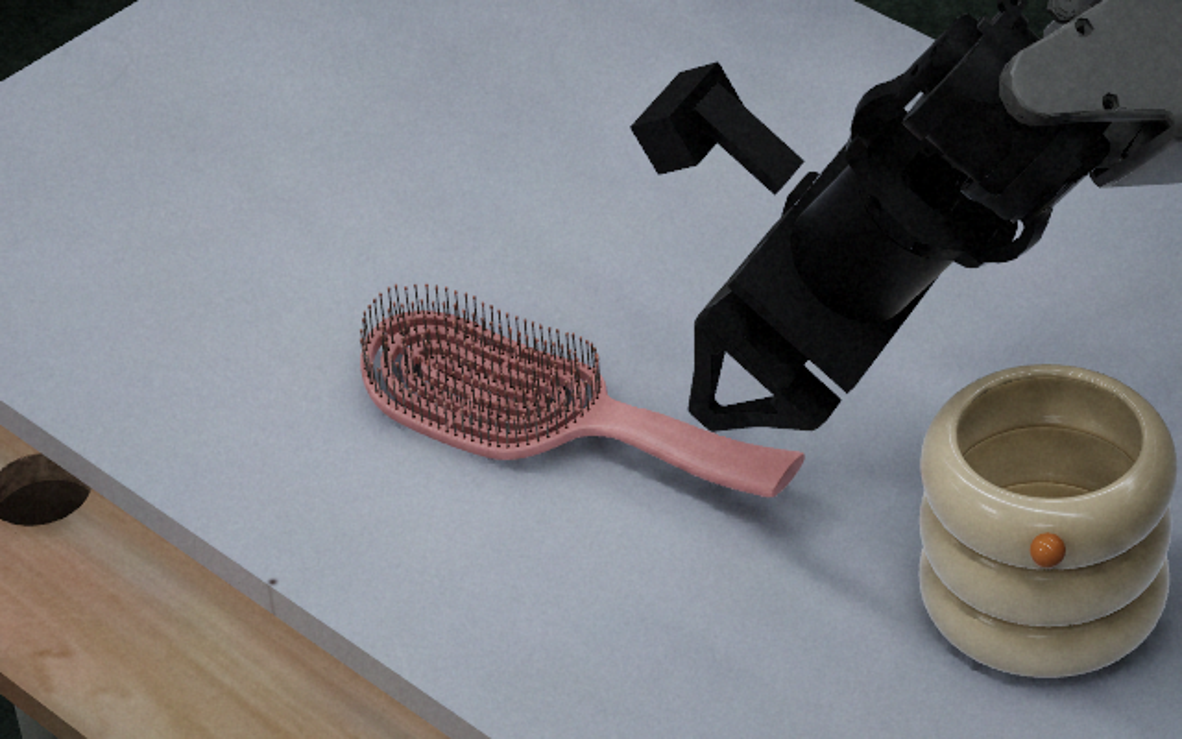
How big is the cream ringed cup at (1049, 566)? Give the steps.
Physical span: about 13.0 cm
Edges: (1049, 364), (1049, 678)
Span in pixels = 678 - 364 = 314 px
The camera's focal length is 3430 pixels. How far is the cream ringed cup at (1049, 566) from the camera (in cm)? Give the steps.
Depth = focal length * physical span / span in pixels = 3430 * 13.0 / 314 = 142.0 cm
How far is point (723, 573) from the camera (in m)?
1.49
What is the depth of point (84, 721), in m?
1.47
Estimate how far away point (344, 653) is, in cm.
148.3
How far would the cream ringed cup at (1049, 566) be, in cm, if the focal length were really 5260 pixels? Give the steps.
Depth = focal length * physical span / span in pixels = 5260 * 13.0 / 314 = 217.8 cm
